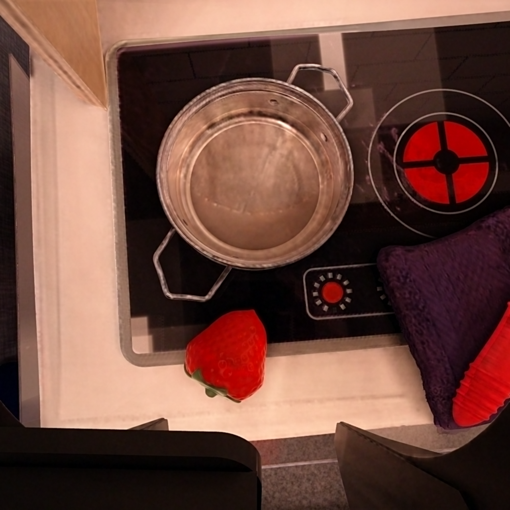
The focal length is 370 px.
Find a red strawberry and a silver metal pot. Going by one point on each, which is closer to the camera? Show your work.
Red strawberry: pixel (219, 370), depth ≈ 17.1 cm
Silver metal pot: pixel (250, 210), depth ≈ 21.7 cm
Comparison: 17.1 < 21.7
Closer: red strawberry
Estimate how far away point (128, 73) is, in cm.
22.7
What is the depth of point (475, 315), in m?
0.20
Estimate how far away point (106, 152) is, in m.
0.23
